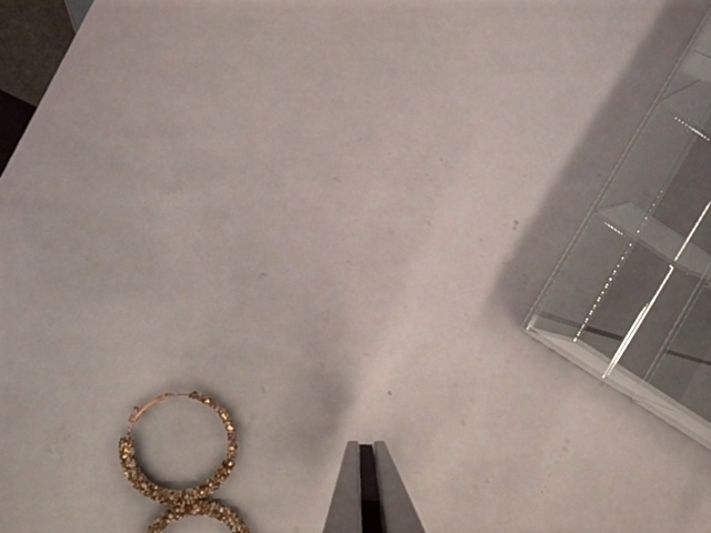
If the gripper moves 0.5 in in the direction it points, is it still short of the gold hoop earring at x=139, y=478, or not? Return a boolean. True
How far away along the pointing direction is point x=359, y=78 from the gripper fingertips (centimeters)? Approximately 2.1 cm
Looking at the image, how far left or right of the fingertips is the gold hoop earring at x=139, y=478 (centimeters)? 8.9 cm to the left
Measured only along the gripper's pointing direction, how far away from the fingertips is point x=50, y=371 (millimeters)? Approximately 23 mm
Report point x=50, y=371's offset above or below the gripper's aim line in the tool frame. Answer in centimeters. 3.6 cm up
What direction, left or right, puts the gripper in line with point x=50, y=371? Left
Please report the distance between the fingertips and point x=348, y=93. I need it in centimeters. Approximately 15.4 cm
